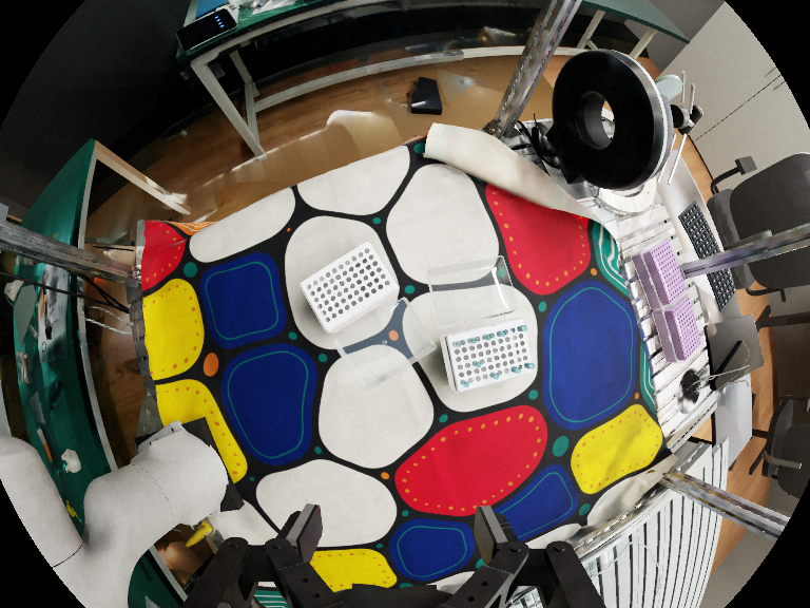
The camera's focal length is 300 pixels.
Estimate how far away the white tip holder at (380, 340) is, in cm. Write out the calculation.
True size ≈ 18.5 cm
Edges: (332, 260), (402, 372)
Size in pixels = √((402 - 332)² + (372 - 260)²) = 132 px
Distance = focal length × true size / size in pixels = 300 × 18.5 / 132 = 42.0 cm
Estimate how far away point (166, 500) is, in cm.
25.0
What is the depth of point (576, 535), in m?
0.408
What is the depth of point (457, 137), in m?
0.475
